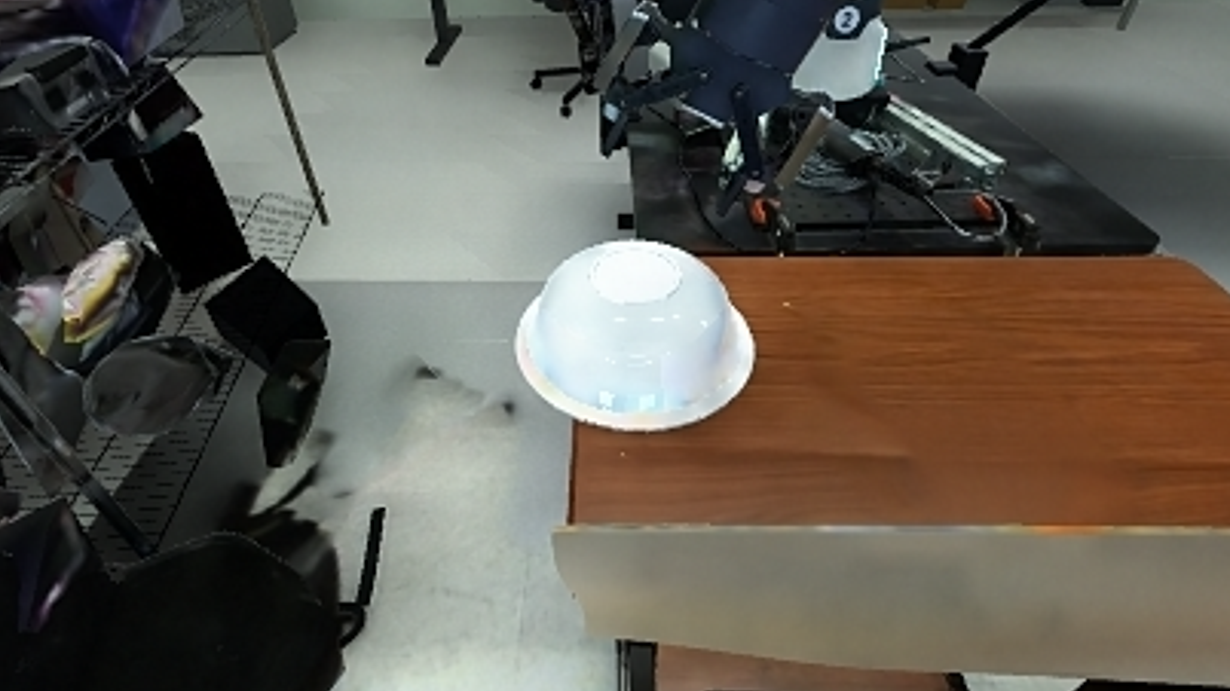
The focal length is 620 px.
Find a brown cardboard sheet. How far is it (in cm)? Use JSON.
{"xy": [1164, 628], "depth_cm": 32.5}
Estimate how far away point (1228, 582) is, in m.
0.267
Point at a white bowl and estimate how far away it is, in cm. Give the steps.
Position in the image: (619, 347)
Endpoints: (559, 269), (706, 415)
Apparent span = √((706 − 559)² + (415 − 269)²) = 207 px
True span ≈ 16.6 cm
Depth = focal length × true span ÷ apparent span = 620 × 16.6 ÷ 207 = 49.7 cm
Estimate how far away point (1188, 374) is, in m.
0.494
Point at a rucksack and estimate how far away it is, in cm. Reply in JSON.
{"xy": [188, 674], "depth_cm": 87.8}
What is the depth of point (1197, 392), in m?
0.479
